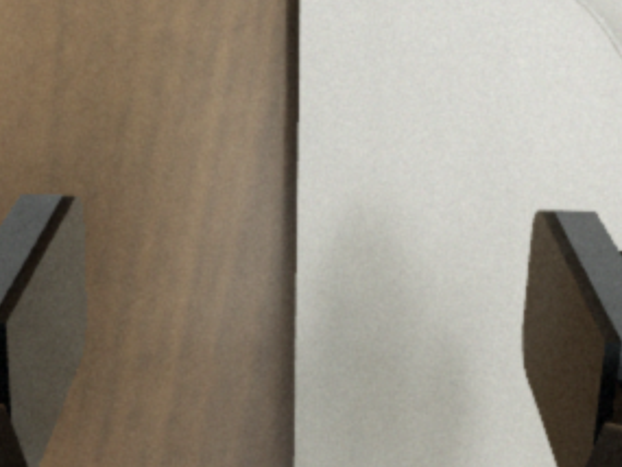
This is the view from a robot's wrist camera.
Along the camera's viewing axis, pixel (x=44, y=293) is 5.2 inches out.
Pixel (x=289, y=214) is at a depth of 9.0 inches.
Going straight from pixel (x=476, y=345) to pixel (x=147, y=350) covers 2.3 inches.
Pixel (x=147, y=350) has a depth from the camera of 8.9 inches.
